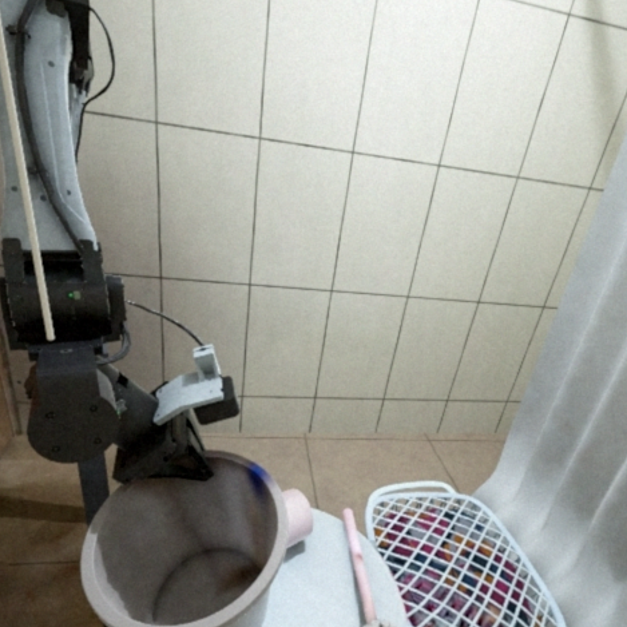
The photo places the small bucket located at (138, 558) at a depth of 434 millimeters.
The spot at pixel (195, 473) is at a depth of 448 millimeters.
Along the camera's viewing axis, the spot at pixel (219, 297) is 1494 millimeters out.
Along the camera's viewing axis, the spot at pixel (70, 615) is 955 millimeters out.
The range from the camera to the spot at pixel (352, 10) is 1264 millimeters.
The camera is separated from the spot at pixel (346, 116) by 1356 millimeters.
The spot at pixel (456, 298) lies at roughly 1638 millimeters from the camera.
